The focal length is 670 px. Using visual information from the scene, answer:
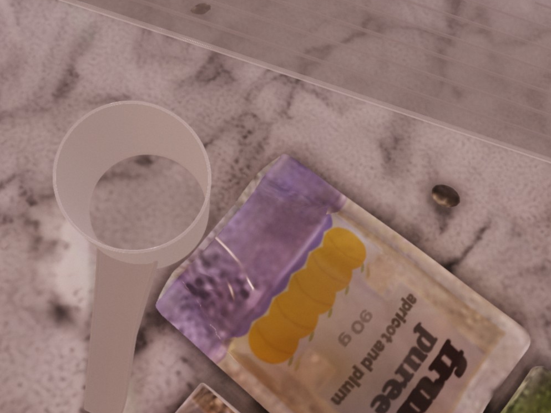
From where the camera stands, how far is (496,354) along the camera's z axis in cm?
23.0

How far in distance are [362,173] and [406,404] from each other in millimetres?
86

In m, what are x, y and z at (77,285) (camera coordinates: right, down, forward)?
(-0.069, 0.028, 0.233)

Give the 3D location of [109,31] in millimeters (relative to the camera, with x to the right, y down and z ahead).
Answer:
(-64, -68, 257)

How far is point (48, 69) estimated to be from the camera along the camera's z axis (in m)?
0.250

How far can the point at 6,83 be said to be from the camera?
0.810 ft

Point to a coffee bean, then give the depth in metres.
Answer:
(438, 192), 0.252 metres

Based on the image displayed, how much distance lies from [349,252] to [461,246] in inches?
2.17

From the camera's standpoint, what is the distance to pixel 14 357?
225mm

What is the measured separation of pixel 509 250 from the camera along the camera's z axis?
10.02 inches

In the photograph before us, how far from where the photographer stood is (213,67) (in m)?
0.258

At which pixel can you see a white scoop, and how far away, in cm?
[110, 365], 21.6 cm

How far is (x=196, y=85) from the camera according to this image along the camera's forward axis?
0.839ft

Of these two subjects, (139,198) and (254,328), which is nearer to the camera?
(254,328)

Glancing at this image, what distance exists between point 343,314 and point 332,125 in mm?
80

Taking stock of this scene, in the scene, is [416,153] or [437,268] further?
[416,153]

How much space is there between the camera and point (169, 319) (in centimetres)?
22.0
